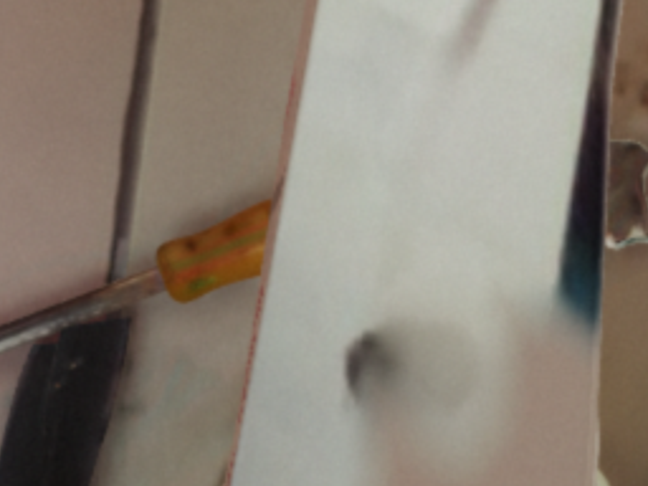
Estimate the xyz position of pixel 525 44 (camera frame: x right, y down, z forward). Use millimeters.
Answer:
(48, -47, 1151)

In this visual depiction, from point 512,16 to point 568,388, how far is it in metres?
0.091

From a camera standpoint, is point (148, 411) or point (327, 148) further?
point (148, 411)

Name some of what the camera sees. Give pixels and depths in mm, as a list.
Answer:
- yellow handled screwdriver (193,256): 1344 mm
- black strip (49,393): 1342 mm

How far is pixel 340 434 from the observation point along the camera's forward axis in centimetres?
112.7

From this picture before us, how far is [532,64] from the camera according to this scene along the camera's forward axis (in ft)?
3.773

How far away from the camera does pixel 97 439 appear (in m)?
1.337

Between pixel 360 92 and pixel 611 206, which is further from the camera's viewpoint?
pixel 611 206

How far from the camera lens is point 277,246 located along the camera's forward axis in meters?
1.141

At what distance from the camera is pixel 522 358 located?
1131mm

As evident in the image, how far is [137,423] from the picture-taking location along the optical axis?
1349mm

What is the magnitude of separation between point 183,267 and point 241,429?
0.217 m

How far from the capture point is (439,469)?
3.687 ft

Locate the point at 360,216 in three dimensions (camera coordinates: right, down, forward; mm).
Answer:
(9, -6, 1141)

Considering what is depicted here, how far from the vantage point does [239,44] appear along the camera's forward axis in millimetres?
1378

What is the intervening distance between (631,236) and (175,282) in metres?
0.127

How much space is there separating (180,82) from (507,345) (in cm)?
26.6
